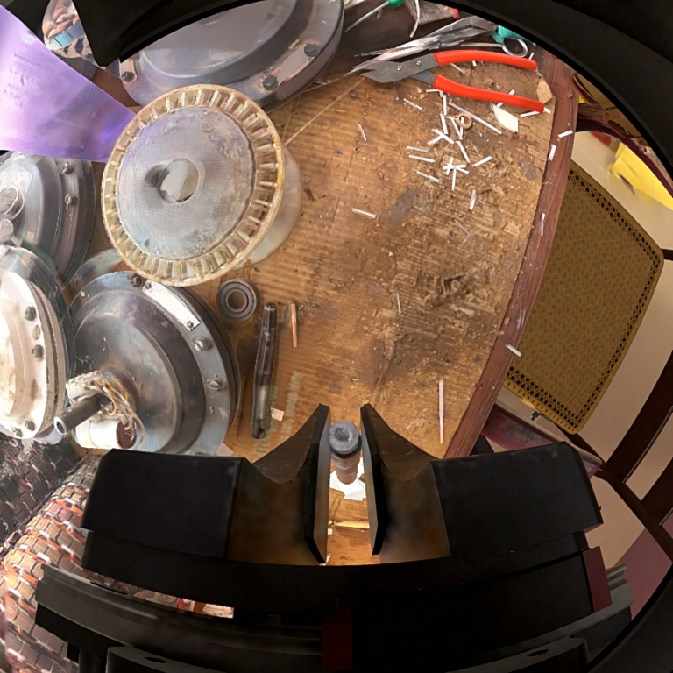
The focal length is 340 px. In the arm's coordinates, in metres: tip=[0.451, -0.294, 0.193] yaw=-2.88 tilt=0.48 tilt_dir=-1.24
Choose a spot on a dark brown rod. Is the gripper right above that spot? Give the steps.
Dark brown rod: pixel (271, 323)
Spot straight below the gripper: (347, 323)
Error right in the picture ≈ -0.061 m
Error up in the picture ≈ 0.004 m
Picture right, in the arm's axes = (cos(yaw), sin(yaw)) = (cos(-2.88), sin(-2.88)) = (-0.966, -0.259)
Picture up, in the arm's axes = (-sin(yaw), cos(yaw)) = (0.259, -0.966)
Move = error right × picture right + error up × picture up = -0.061 × (-0.966, -0.259) + 0.004 × (0.259, -0.966) = (0.060, 0.012) m
Target = tip + move = (0.451, -0.294) + (0.060, 0.012) = (0.511, -0.282) m
Length of the move = √(0.060² + 0.012²) = 0.061 m
Lined up (within 0.02 m)? 0.061 ≥ 0.02, so no
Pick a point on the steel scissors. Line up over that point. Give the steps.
Steel scissors: pixel (414, 46)
Spot straight below the gripper: (347, 323)
Error right in the picture ≈ 0.064 m
Error up in the picture ≈ 0.238 m
Picture right, in the arm's axes = (cos(yaw), sin(yaw)) = (cos(-2.88), sin(-2.88)) = (-0.966, -0.259)
Picture up, in the arm's axes = (-sin(yaw), cos(yaw)) = (0.259, -0.966)
Move = error right × picture right + error up × picture up = 0.064 × (-0.966, -0.259) + 0.238 × (0.259, -0.966) = (0.000, -0.246) m
Target = tip + move = (0.451, -0.294) + (0.000, -0.246) = (0.451, -0.540) m
Length of the move = √(0.000² + (-0.246)²) = 0.246 m
Lined up before moving (within 0.02 m)? 0.246 ≥ 0.02, so no
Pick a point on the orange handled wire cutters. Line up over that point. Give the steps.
Orange handled wire cutters: pixel (394, 70)
Spot straight below the gripper: (347, 323)
Error right in the picture ≈ 0.045 m
Error up in the picture ≈ 0.210 m
Picture right, in the arm's axes = (cos(yaw), sin(yaw)) = (cos(-2.88), sin(-2.88)) = (-0.966, -0.259)
Picture up, in the arm's axes = (-sin(yaw), cos(yaw)) = (0.259, -0.966)
Move = error right × picture right + error up × picture up = 0.045 × (-0.966, -0.259) + 0.210 × (0.259, -0.966) = (0.011, -0.215) m
Target = tip + move = (0.451, -0.294) + (0.011, -0.215) = (0.462, -0.509) m
Length of the move = √(0.011² + (-0.215)²) = 0.215 m
Lined up before moving (within 0.02 m)? 0.215 ≥ 0.02, so no
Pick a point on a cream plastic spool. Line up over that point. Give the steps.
Cream plastic spool: pixel (223, 154)
Spot straight below the gripper: (347, 323)
Error right in the picture ≈ -0.065 m
Error up in the picture ≈ 0.122 m
Picture right, in the arm's axes = (cos(yaw), sin(yaw)) = (cos(-2.88), sin(-2.88)) = (-0.966, -0.259)
Picture up, in the arm's axes = (-sin(yaw), cos(yaw)) = (0.259, -0.966)
Move = error right × picture right + error up × picture up = -0.065 × (-0.966, -0.259) + 0.122 × (0.259, -0.966) = (0.094, -0.101) m
Target = tip + move = (0.451, -0.294) + (0.094, -0.101) = (0.545, -0.395) m
Length of the move = √(0.094² + (-0.101)²) = 0.138 m
Lined up before moving (within 0.02 m)? 0.138 ≥ 0.02, so no
